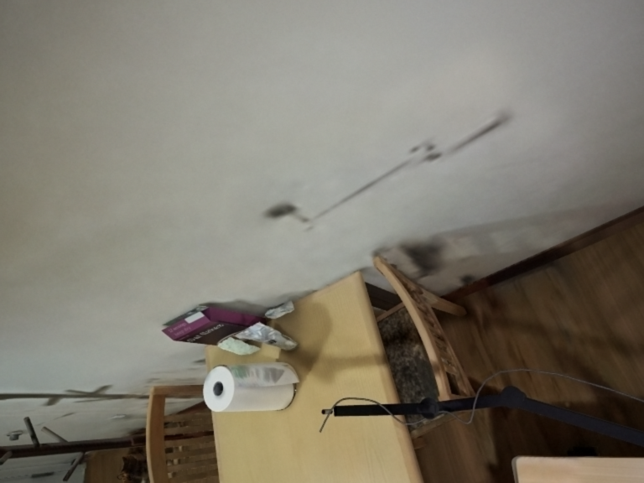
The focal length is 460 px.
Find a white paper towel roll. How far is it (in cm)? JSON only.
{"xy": [248, 383], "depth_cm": 139.7}
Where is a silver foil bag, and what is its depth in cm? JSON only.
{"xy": [278, 340], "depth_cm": 157.8}
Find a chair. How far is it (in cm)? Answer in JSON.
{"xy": [158, 397], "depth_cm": 184.3}
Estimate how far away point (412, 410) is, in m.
0.882
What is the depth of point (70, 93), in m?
0.722
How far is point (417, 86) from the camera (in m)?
0.899
